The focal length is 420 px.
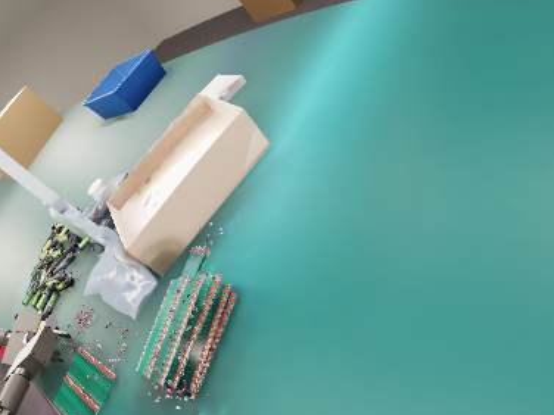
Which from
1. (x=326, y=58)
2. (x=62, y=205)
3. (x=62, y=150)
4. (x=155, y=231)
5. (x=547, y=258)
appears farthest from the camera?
(x=62, y=150)

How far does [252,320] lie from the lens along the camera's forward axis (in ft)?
2.320

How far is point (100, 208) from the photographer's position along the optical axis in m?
1.248

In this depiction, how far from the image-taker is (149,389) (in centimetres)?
73.2

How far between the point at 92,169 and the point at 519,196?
1610 mm

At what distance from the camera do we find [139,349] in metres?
0.819

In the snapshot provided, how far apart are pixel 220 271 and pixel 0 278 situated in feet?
4.693

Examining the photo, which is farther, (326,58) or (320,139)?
(326,58)

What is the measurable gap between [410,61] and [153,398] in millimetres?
914

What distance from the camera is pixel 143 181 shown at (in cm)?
114.7

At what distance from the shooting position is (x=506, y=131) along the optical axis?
65.8cm

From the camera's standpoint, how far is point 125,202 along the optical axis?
113.6cm

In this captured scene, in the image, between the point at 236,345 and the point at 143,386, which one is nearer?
the point at 236,345

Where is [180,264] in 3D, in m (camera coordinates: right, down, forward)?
(-0.215, 0.124, 0.920)

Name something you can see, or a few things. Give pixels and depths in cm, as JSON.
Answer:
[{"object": "translucent plastic bag", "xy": [125, 271], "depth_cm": 96.8}, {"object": "green board", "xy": [83, 399], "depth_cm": 81.2}, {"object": "beige box", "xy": [204, 190], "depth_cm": 93.3}]

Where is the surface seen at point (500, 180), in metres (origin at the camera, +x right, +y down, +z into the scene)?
(0.352, -0.051, 0.609)

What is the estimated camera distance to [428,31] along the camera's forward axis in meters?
0.972

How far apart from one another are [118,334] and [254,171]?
1.612 ft
